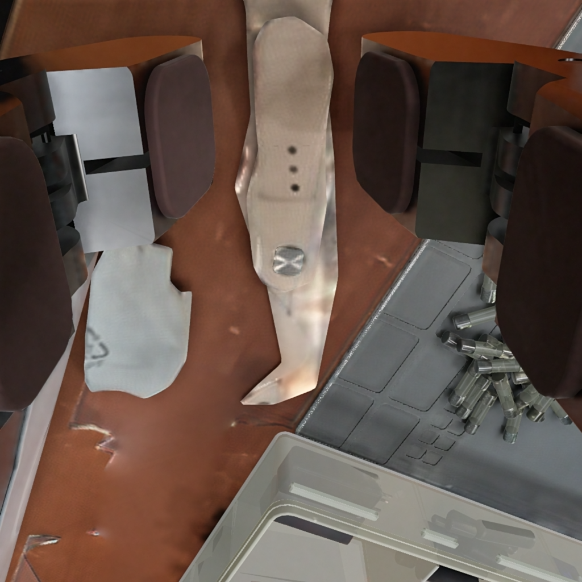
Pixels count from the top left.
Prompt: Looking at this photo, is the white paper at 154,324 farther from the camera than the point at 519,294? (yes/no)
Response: Yes

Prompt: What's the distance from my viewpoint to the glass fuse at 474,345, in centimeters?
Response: About 20.5cm

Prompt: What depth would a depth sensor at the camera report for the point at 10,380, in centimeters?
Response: About 6.6cm

